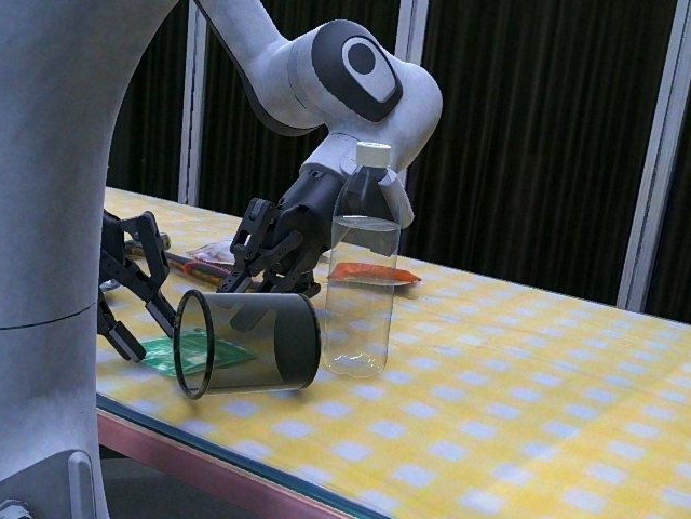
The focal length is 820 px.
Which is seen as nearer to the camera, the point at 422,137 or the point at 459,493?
the point at 459,493

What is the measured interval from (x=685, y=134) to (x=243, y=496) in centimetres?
105.4

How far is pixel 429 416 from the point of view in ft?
2.250

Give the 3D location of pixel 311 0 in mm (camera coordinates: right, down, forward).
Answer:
(-68, -517, 1650)

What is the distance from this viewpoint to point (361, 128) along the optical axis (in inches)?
33.72

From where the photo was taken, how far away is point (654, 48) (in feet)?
4.427

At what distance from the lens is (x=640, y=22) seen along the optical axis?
135.4 centimetres

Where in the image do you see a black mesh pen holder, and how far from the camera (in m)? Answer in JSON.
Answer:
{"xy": [231, 328], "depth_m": 0.636}

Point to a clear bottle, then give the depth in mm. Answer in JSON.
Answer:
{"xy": [358, 333], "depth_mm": 731}

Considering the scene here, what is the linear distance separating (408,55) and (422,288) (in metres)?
0.632

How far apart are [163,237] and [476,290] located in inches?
17.00

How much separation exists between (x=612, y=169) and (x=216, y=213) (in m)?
0.689

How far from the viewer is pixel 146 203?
1.464 meters

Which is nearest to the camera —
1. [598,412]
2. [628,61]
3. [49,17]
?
[49,17]

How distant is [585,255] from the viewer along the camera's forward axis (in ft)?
4.768

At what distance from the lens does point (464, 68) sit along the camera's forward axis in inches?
59.89

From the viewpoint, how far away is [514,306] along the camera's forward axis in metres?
1.065

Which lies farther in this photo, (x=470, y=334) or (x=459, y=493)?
(x=470, y=334)

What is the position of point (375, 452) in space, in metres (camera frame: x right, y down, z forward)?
(0.022, 0.143, 0.610)
